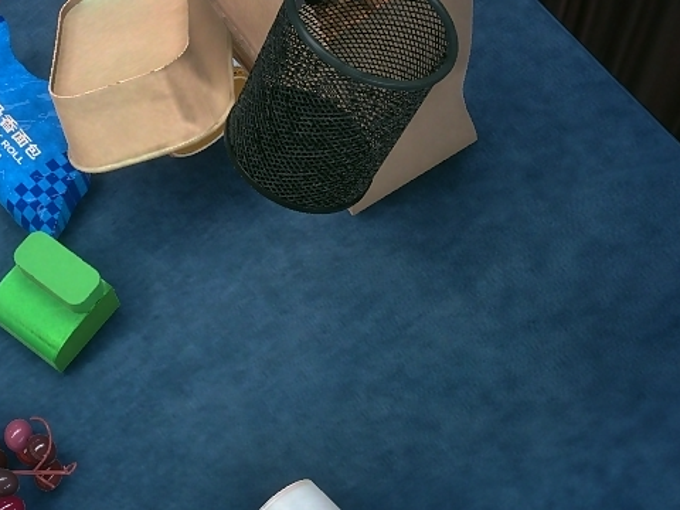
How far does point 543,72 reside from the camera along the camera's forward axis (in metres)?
1.022

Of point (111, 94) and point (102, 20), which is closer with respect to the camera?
point (111, 94)

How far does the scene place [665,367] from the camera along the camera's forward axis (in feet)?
3.077

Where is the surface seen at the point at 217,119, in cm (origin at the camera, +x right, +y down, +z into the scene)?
(-7.9, -8.8, 89.2)

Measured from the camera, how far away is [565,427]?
923mm

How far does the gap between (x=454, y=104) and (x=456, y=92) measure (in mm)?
15

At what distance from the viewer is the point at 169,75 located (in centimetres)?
86.4

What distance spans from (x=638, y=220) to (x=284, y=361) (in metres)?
0.271

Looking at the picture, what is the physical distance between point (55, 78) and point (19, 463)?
0.842 feet

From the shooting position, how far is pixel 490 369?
939 mm

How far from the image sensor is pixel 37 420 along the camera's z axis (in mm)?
894

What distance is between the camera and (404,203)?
984 millimetres

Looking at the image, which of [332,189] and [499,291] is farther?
[499,291]

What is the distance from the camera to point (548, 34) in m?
1.034

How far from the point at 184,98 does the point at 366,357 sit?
0.711ft

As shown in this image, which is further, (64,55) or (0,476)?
(64,55)

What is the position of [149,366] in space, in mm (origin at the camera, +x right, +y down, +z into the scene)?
(-130, 76, 941)

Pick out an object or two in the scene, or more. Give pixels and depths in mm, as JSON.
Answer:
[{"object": "black mesh pen cup", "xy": [282, 174], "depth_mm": 669}, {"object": "green block", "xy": [33, 308], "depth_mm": 920}]
